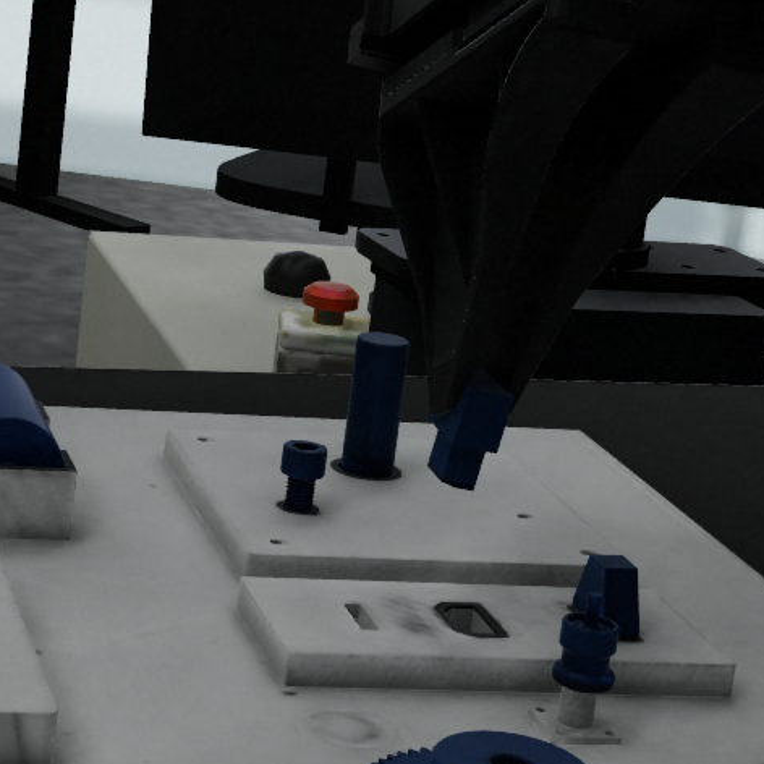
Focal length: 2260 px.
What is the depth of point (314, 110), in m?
1.928
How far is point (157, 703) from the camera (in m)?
0.529
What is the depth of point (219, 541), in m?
0.640
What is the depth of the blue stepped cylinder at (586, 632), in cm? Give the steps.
Physical size ≈ 2.4 cm
Opposite edges: (581, 692), (591, 591)
Apparent size = sqrt((591 - 581)^2 + (692 - 591)^2) = 101 px
Distance from the camera = focal length * physical size / apparent size = 2260 * 2.4 / 101 = 53.7 cm
